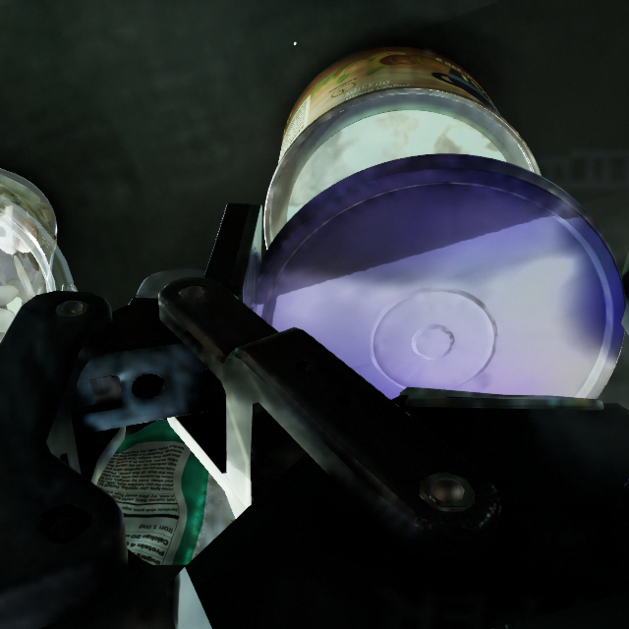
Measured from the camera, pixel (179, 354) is twelve centimetres away.
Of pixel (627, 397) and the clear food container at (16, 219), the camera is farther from pixel (627, 397).
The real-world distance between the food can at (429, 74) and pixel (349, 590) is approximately eighteen centimetres.
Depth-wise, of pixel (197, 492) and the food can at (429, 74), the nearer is the food can at (429, 74).
